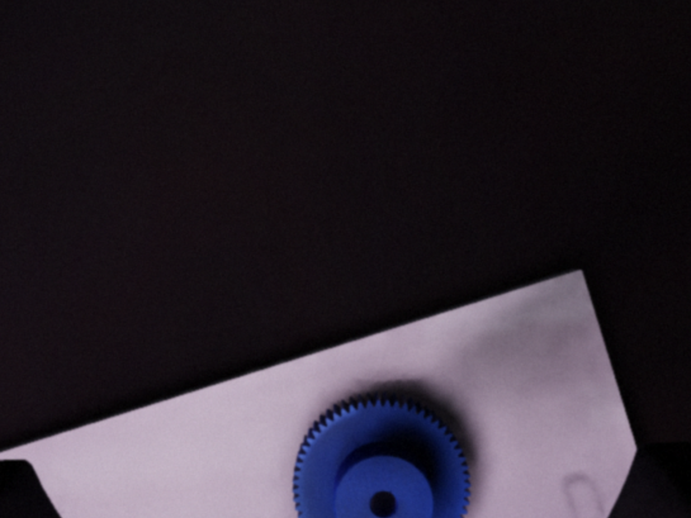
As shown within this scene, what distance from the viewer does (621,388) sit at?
0.205m

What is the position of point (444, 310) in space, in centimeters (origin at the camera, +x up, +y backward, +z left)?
(-1.9, -19.9, -3.6)

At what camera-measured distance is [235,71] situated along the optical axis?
7.75 inches

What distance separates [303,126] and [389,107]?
3.3 cm

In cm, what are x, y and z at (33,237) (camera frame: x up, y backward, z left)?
(0.8, -20.0, 11.8)

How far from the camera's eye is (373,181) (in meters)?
0.199

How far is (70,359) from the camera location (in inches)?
7.96

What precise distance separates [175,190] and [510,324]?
13.4 cm

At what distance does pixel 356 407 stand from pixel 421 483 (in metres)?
0.032

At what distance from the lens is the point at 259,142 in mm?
198

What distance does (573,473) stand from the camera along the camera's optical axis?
20.0 cm

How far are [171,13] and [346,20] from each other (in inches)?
2.58

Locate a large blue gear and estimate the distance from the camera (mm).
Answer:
(398,500), 178 mm

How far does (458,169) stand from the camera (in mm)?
199

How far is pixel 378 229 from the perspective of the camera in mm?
200
